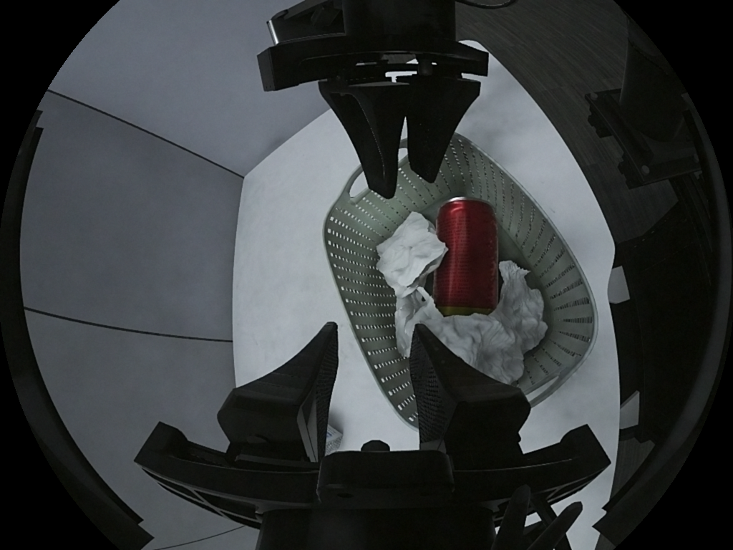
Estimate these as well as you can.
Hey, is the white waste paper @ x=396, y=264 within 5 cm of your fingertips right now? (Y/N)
N
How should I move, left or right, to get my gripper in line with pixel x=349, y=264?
left
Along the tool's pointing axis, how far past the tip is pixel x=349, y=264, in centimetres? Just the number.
11.7
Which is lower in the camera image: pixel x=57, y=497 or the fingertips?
pixel x=57, y=497
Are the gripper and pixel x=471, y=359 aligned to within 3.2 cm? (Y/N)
N
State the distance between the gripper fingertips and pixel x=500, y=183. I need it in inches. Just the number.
5.7
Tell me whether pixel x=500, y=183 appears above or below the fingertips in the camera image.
above
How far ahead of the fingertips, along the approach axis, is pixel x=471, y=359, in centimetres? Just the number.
1.3
